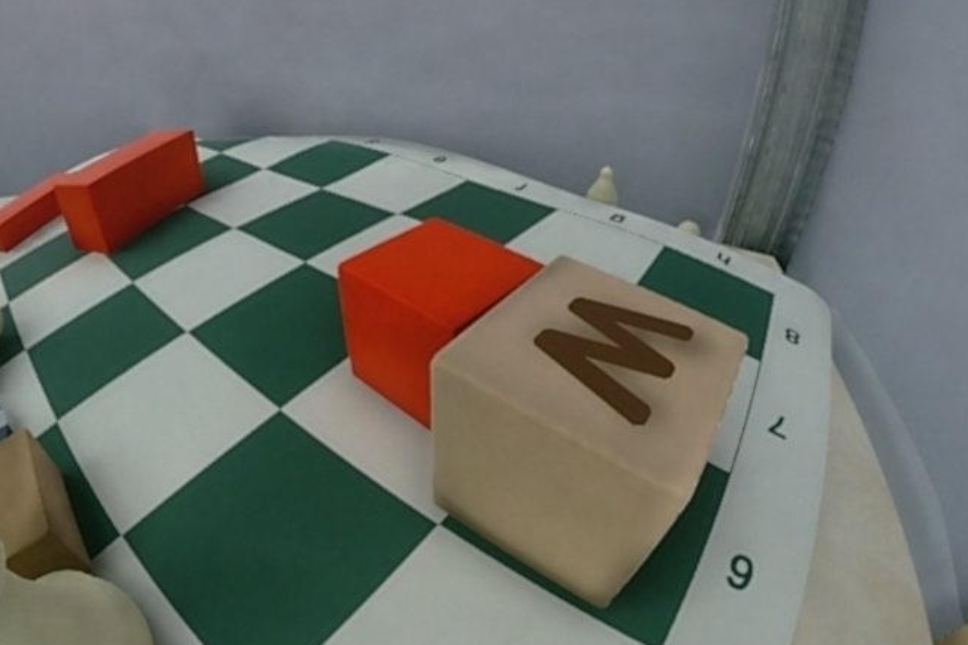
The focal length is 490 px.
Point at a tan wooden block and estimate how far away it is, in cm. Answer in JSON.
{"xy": [575, 394], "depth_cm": 4.9}
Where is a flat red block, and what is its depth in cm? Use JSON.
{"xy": [24, 218], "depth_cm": 13.9}
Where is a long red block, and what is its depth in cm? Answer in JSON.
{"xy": [135, 205], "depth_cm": 13.4}
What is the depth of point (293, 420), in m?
0.084
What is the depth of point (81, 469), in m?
0.071
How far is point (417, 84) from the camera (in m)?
0.202
